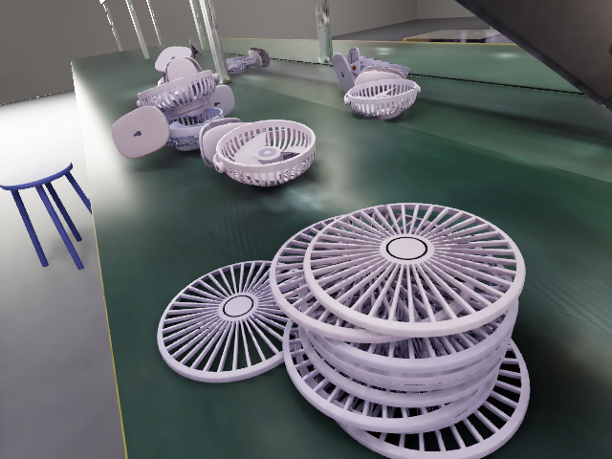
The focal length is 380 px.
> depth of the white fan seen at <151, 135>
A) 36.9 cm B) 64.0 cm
B) 64.0 cm
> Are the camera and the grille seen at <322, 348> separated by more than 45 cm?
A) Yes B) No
B) No
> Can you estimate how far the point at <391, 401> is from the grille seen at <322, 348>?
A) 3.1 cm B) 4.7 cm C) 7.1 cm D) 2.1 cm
B) 4.7 cm
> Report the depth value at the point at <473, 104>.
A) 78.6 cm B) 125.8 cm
A) 78.6 cm
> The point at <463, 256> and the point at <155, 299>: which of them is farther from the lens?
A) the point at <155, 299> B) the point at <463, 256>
A) the point at <155, 299>
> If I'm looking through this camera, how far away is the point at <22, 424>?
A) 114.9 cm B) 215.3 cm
A) 114.9 cm
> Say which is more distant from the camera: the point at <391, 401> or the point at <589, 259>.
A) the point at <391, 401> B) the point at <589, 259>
B) the point at <589, 259>
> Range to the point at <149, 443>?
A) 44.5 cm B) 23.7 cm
B) 23.7 cm
